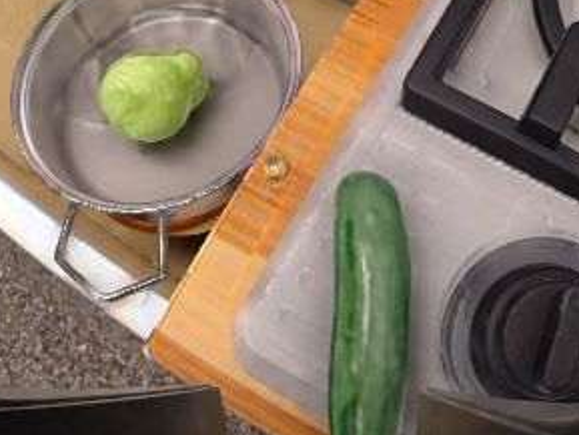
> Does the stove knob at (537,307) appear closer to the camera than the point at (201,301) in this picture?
Yes
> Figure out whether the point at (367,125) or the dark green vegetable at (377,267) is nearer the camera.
The dark green vegetable at (377,267)
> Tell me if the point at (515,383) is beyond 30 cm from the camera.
No
